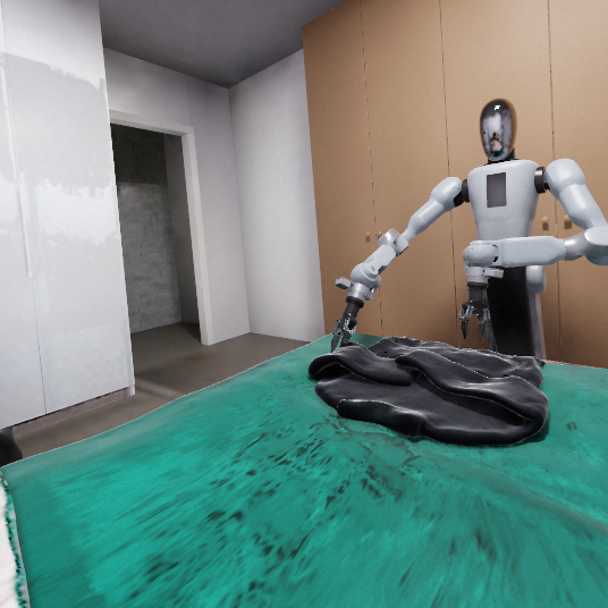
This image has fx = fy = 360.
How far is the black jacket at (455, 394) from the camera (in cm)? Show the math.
Actual span ≈ 61.5 cm
Edge pixels: (307, 371), (547, 409)
Span in pixels = √((547 − 307)² + (409 − 371)²) = 243 px
Depth = focal length × actual span / span in pixels = 360 × 61.5 / 243 = 91.1 cm
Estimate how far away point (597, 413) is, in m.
0.805
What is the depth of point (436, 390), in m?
0.938
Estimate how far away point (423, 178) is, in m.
2.125
